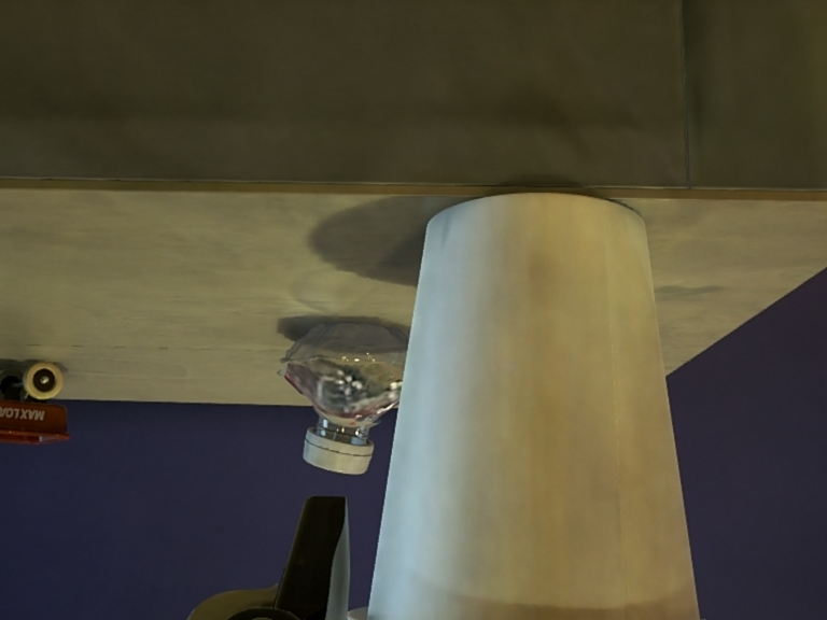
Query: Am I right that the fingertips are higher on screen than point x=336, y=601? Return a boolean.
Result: true
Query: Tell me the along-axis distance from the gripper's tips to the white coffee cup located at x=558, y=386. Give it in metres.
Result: 0.040
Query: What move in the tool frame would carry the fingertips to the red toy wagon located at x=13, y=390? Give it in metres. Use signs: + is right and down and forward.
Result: [-0.265, 0.090, 0.341]
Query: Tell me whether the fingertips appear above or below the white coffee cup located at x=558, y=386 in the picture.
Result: below
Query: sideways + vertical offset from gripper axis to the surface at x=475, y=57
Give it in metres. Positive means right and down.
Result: [-0.016, -0.086]
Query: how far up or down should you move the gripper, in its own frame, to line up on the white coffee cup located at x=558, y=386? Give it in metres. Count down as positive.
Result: -0.012
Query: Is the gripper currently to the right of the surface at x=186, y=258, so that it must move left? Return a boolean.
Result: true
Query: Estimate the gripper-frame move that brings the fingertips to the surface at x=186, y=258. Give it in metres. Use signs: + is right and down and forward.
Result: [-0.105, -0.025, 0.131]
